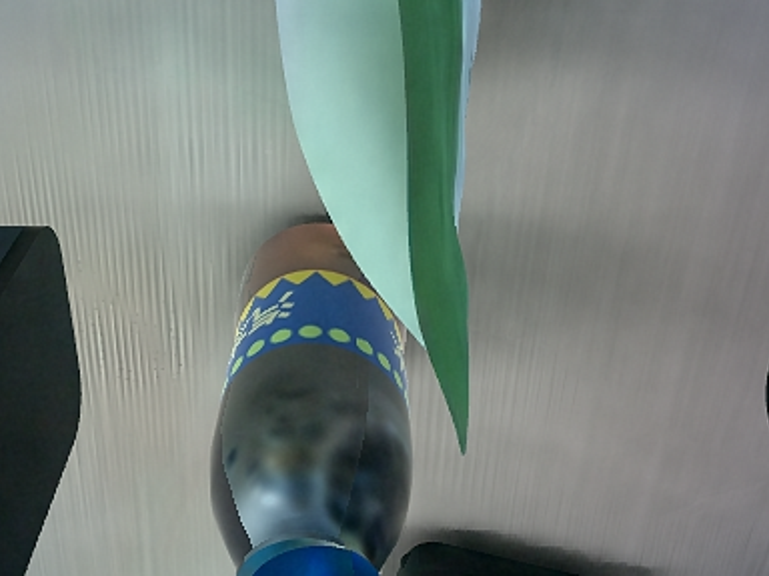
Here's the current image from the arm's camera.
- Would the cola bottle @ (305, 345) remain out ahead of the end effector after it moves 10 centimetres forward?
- yes
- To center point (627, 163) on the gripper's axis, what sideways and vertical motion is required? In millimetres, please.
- To line the gripper up with point (627, 163) in its own frame, it should move 91 millimetres right and 77 millimetres down.
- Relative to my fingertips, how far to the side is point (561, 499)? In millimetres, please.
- 86 millimetres right to line up with point (561, 499).
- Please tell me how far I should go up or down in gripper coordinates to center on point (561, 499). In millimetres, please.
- The TCP, moving up or down in the gripper's own frame to center on point (561, 499), needs to go 224 millimetres down.
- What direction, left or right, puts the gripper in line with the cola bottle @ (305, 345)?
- The answer is left.
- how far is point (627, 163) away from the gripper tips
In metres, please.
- About 0.254 metres from point (627, 163).
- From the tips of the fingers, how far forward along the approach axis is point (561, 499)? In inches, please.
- Around 8.8 inches forward.
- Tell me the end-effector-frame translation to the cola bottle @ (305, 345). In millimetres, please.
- It's 15 millimetres left, 94 millimetres down and 140 millimetres forward.
